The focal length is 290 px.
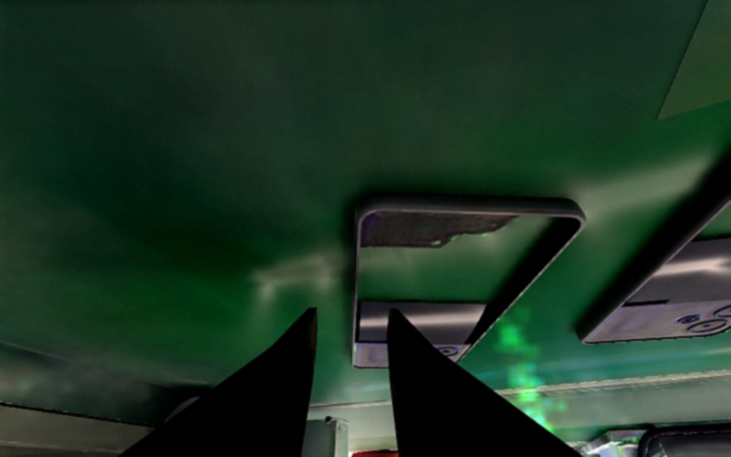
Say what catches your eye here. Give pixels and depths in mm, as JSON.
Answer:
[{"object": "metal rail", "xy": [531, 389], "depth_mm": 295}]

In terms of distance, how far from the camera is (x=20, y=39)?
0.203 feet

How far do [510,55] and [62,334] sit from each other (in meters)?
0.275

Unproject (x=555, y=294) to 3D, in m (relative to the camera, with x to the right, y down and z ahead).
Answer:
(0.096, 0.033, 0.147)

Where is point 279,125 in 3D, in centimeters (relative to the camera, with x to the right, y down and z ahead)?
(-2.3, -2.7, 7.7)

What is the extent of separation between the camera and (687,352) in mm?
214

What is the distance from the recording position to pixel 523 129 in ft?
0.256

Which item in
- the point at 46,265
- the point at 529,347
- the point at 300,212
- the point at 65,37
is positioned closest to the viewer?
the point at 65,37

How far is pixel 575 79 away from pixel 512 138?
1.8 cm

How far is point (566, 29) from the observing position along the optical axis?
61 millimetres

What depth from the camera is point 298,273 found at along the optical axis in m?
0.131

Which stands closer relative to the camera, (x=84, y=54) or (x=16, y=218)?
(x=84, y=54)

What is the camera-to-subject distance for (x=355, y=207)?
0.327 feet

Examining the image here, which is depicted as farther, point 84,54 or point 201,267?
point 201,267

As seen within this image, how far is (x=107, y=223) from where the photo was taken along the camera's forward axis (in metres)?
0.106

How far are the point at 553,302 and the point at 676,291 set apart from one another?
4.8 centimetres

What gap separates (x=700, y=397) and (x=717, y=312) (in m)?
0.309

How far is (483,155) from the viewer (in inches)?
3.32
